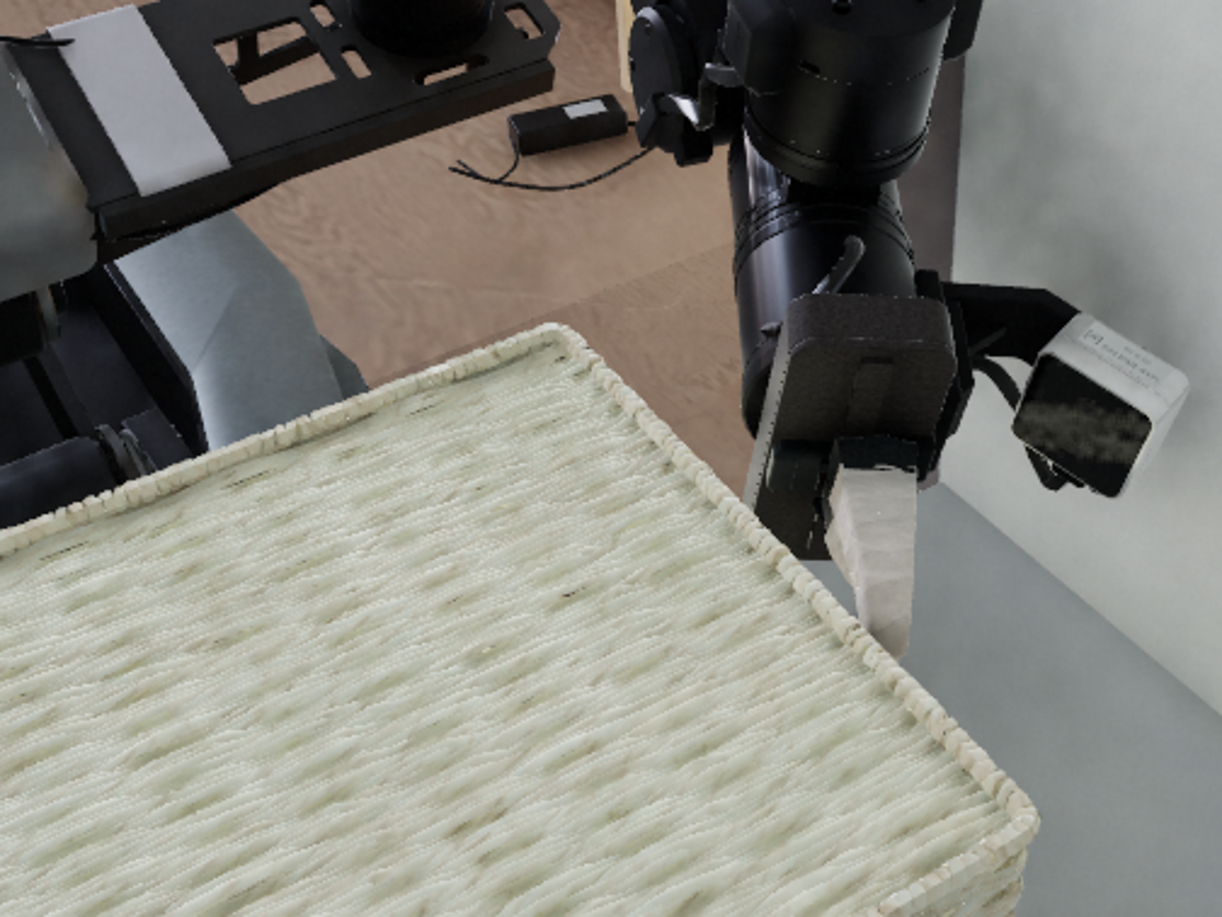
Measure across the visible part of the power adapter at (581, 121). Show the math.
Real span ≈ 13.0 cm
Opposite edges: (511, 137), (627, 112)
Apparent span = √((627 - 511)² + (137 - 112)²) = 119 px
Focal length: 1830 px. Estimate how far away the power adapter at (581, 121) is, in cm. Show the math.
Depth = focal length × real span / apparent span = 1830 × 13.0 / 119 = 199.9 cm
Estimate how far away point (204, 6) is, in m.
1.130
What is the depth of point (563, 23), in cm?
223.3
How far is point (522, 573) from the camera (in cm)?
50.6
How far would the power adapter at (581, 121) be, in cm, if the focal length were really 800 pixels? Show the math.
Depth = focal length × real span / apparent span = 800 × 13.0 / 119 = 87.4 cm
